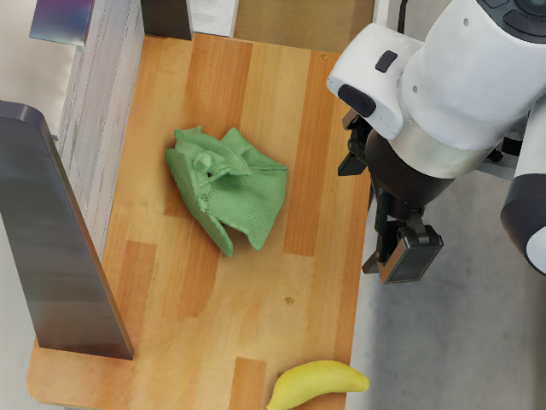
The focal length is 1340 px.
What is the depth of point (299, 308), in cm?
127.3
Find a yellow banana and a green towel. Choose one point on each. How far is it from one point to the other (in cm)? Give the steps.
Yellow banana: pixel (293, 389), depth ≈ 121.5 cm
Green towel: pixel (241, 171), depth ≈ 124.9 cm
Gap across the image ≈ 20.4 cm
Depth gap = 124.9 - 121.5 = 3.4 cm
Distance = √(gap across the image² + depth gap²) = √(20.4² + 3.4²) = 20.7 cm
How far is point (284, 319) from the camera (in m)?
1.267
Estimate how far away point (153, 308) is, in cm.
126.0
